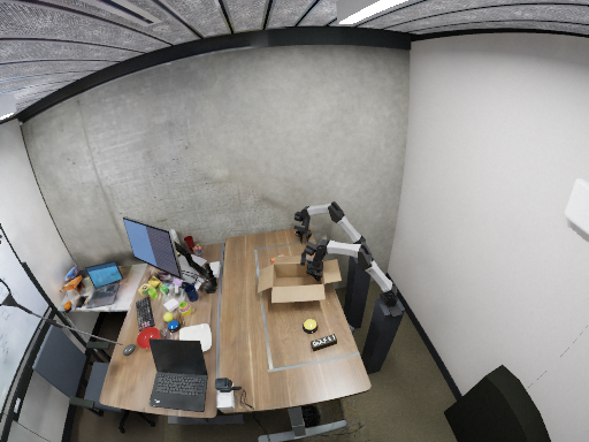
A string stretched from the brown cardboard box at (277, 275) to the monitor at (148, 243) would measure 0.97 m.
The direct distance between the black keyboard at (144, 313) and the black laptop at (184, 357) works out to 0.57 m.
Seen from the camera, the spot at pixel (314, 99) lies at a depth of 1.73 m.
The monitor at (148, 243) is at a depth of 1.68 m.
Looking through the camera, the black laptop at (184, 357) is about 1.16 m away.
